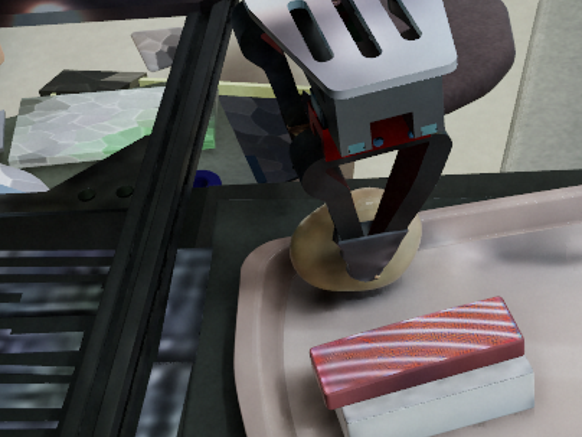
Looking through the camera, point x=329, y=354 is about 49 cm away.
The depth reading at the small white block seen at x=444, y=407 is 49 cm.
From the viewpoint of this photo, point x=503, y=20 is 102 cm away.
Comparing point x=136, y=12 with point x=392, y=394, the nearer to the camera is point x=392, y=394.
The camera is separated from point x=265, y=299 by 55 cm.
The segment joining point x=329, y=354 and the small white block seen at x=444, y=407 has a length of 5 cm.
